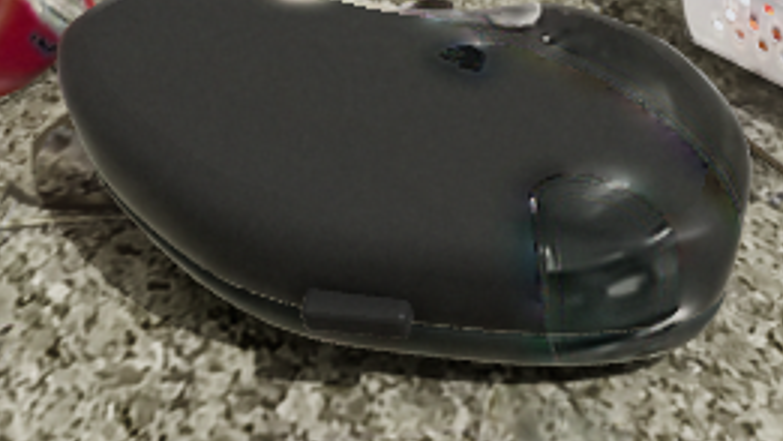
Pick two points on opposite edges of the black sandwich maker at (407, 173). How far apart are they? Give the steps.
Physical size ≈ 22.6 cm
Edge pixels: (84, 147), (746, 201)
Size in pixels = √((746 − 84)² + (201 − 147)²) = 664 px
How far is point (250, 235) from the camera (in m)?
0.274
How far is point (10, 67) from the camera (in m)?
0.408
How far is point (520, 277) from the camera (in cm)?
26.6
